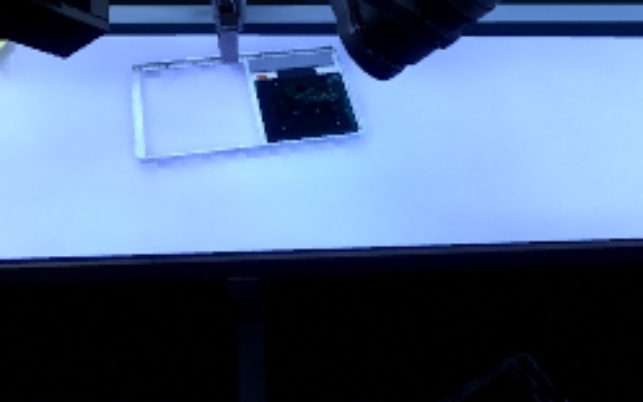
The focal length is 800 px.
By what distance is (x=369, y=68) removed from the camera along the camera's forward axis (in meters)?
0.663

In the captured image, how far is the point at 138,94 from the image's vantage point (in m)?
0.986

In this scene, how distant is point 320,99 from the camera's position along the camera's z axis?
3.246 feet

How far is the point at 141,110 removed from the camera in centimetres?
96.8

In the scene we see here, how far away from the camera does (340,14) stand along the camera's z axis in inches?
26.35
